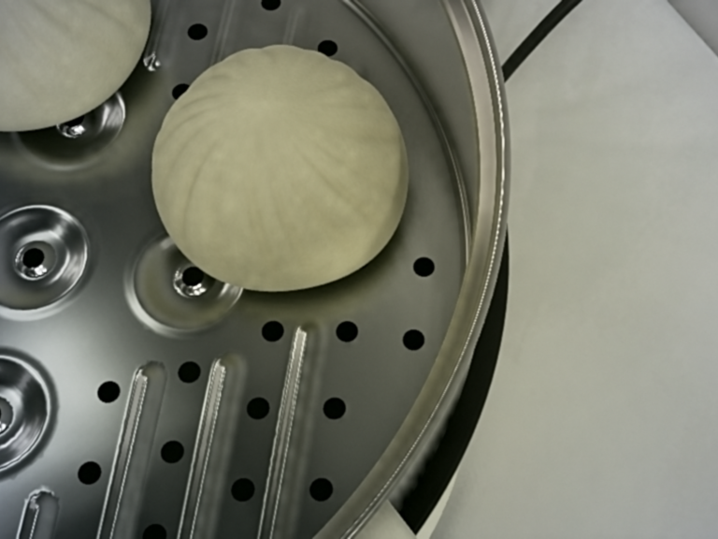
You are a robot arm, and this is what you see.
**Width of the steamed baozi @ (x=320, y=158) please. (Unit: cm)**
approximately 7.6 centimetres

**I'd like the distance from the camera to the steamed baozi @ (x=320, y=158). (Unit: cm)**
approximately 31.7 centimetres

